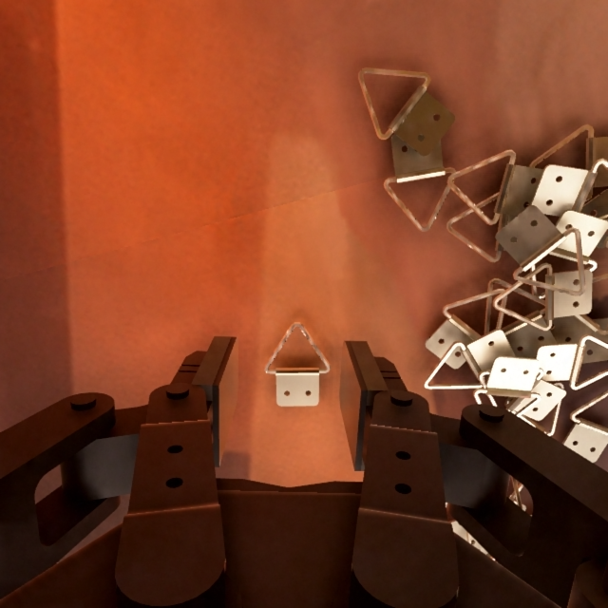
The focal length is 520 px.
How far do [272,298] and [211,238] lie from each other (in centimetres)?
2.7

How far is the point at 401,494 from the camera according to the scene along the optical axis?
2.97 inches

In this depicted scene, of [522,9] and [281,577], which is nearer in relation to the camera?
[281,577]

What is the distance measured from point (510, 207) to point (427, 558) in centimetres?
12.3

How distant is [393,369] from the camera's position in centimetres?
14.5

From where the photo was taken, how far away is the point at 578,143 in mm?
157

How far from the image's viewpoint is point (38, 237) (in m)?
0.163

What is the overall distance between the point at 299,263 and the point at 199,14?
77 millimetres

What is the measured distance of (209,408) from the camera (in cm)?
11.9

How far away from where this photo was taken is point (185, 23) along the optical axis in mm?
146

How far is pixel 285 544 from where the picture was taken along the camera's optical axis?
7.3 centimetres

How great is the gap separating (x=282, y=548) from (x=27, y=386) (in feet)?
0.459

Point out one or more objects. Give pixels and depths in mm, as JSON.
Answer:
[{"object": "triangular metal fastener", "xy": [286, 376], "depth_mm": 174}]

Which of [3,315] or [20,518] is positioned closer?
[20,518]

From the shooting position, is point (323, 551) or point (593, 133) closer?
point (323, 551)

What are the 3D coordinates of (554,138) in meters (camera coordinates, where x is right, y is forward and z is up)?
(0.076, 0.156, 0.050)

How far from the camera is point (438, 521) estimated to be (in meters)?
0.067

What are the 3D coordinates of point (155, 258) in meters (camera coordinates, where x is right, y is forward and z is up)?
(-0.048, 0.166, 0.014)
